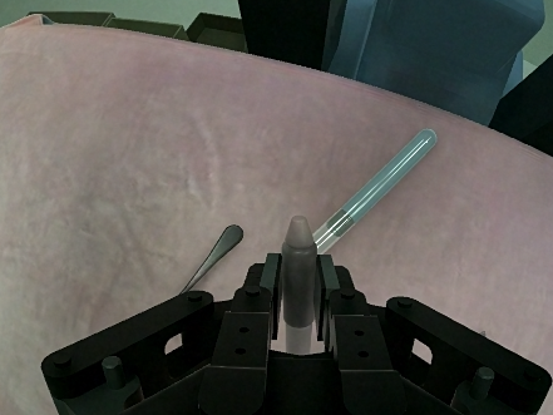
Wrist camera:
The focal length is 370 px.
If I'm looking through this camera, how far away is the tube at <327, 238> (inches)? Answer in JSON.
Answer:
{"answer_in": 12.4}
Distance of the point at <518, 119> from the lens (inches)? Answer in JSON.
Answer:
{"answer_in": 21.1}
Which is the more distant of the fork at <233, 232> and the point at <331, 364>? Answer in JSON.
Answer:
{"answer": "fork at <233, 232>"}
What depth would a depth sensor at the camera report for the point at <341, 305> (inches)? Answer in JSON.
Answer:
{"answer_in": 4.3}
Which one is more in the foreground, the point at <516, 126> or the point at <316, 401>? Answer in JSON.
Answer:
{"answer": "point at <316, 401>"}
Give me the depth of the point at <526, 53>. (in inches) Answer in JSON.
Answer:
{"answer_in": 43.8}
